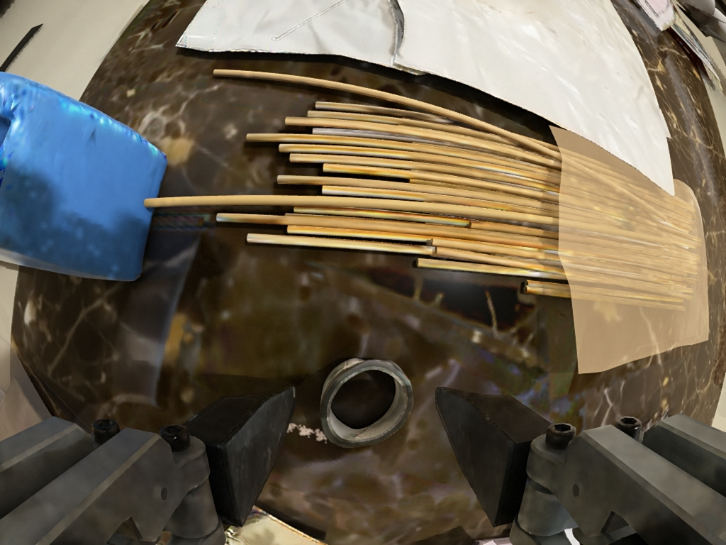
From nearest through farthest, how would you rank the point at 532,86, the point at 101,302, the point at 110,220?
the point at 110,220 → the point at 101,302 → the point at 532,86

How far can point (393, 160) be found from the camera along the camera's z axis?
0.120 m

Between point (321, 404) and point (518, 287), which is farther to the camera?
point (518, 287)

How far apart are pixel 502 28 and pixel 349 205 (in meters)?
0.146

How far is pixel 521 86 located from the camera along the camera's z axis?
126mm

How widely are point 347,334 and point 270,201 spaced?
0.189ft

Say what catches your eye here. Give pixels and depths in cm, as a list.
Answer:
- bamboo stick (443,208): 11.4 cm
- small tape roll (348,370): 10.2 cm

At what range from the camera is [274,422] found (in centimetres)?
7.6

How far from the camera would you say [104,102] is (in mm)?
111

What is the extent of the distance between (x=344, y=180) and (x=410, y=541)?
17.3 cm

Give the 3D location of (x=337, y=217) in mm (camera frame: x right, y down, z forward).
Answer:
(-9, -21, 116)

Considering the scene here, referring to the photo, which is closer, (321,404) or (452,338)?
(321,404)

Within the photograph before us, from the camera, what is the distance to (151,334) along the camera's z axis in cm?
11.0

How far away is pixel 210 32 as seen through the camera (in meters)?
0.115

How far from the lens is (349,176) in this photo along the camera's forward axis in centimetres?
12.4

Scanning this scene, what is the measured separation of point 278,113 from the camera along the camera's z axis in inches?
4.80

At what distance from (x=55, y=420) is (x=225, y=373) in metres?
0.091

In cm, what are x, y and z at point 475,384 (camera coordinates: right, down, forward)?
(4.9, 4.9, 12.4)
